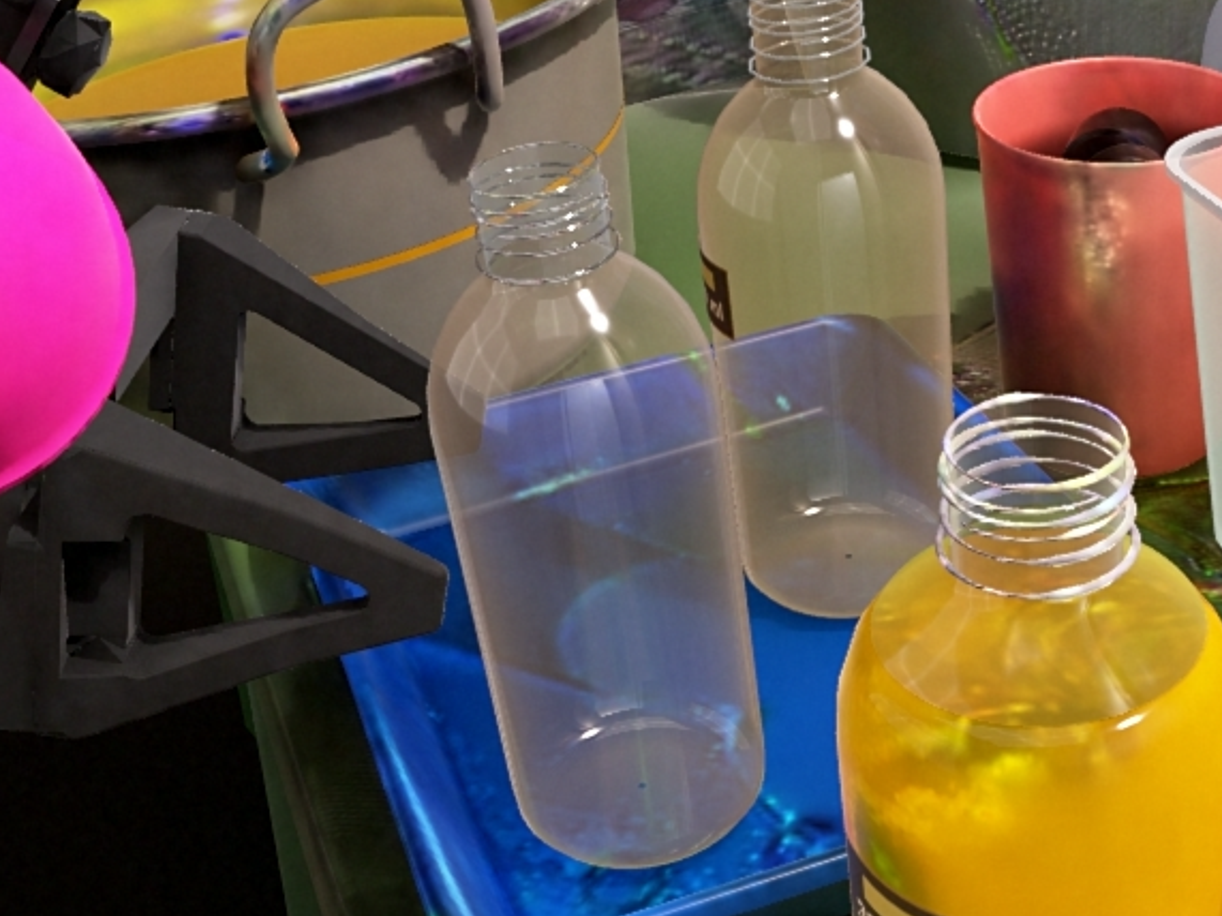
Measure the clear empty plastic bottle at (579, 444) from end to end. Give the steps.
Actual size ~ 16.3 cm
Edges: (542, 141), (633, 868)
Apparent size = sqrt((633 - 542)**2 + (868 - 141)**2) = 733 px
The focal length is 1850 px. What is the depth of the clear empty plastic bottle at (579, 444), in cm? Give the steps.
Depth = focal length * actual size / apparent size = 1850 * 16.3 / 733 = 41.1 cm
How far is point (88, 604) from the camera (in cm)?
35.4
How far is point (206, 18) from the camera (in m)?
0.739
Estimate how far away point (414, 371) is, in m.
0.434
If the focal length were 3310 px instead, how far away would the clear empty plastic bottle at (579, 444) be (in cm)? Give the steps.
Depth = focal length * actual size / apparent size = 3310 * 16.3 / 733 = 73.6 cm
